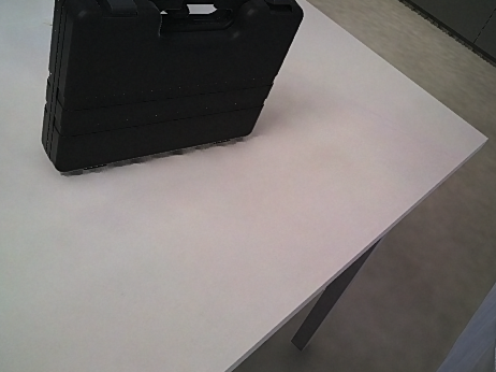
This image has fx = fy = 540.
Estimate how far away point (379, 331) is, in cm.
157.0
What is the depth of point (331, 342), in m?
1.484
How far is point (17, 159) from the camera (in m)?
0.601
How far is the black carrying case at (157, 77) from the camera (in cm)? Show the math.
Actual span: about 26.7 cm
Edge pixels: (49, 75), (273, 81)
Span in pixels = sqrt((273 - 49)^2 + (81 - 75)^2) = 224 px
Distance = focal length * actual span / span in pixels = 540 * 26.7 / 224 = 64.4 cm
